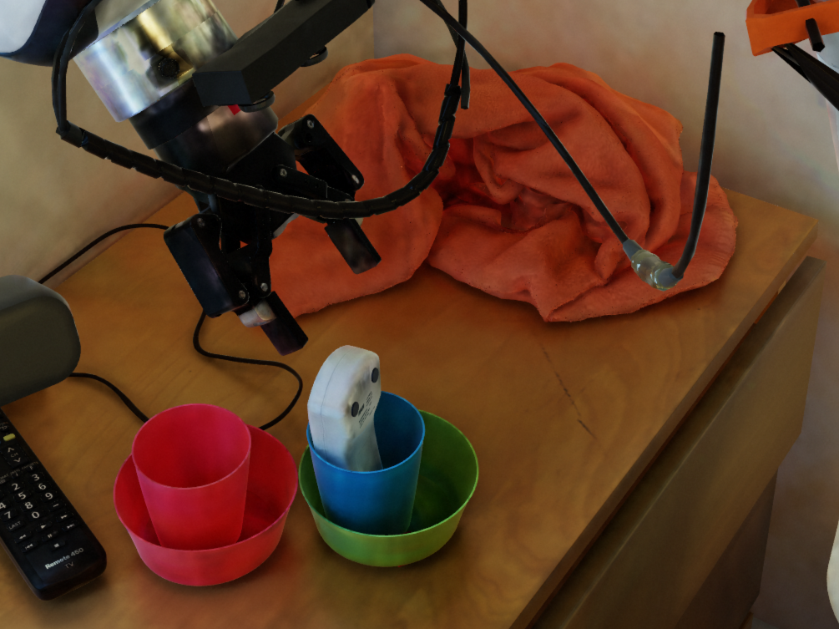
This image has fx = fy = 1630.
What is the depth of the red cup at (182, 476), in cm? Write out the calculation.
Actual size ≈ 6.9 cm
Edges: (137, 476), (247, 476)
Apparent size = 247 - 137 = 110 px
Distance = focal length × actual size / apparent size = 1630 × 6.9 / 110 = 102.2 cm
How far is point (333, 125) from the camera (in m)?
1.329
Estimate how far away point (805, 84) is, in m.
1.416
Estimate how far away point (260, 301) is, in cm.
96.2
